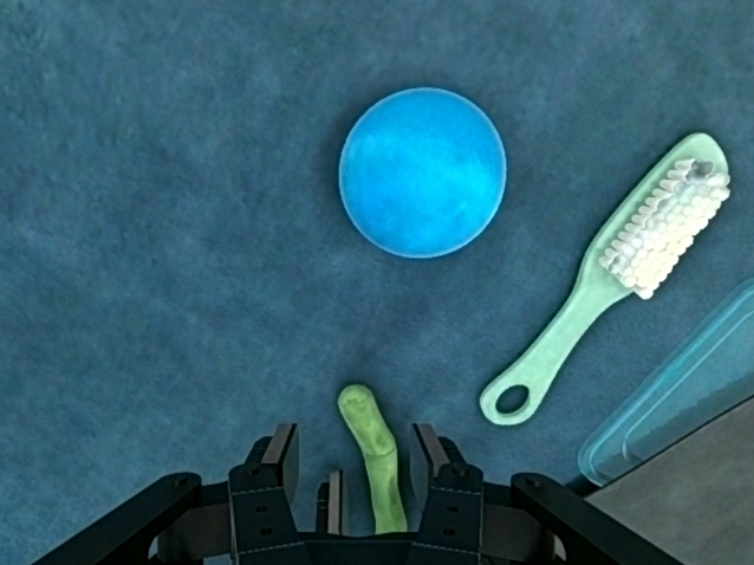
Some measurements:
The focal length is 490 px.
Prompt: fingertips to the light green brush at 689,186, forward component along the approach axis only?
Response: 1.4 inches

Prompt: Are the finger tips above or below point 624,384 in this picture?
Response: below

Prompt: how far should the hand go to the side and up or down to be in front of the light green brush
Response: 5.4 inches to the right / 3.9 inches up

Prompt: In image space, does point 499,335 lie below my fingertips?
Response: no

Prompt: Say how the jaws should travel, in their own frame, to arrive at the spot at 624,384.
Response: 5.6 inches to the right / 0.1 inches up / 3.2 inches forward

